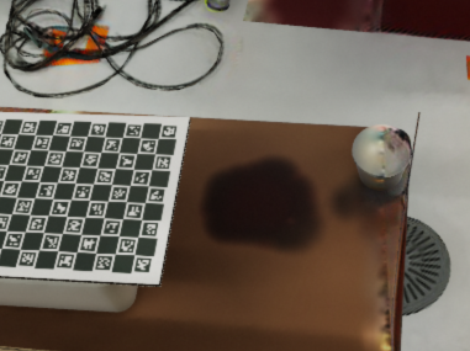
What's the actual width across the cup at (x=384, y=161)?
approx. 2.7 inches
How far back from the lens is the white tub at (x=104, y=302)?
approx. 32.1 inches
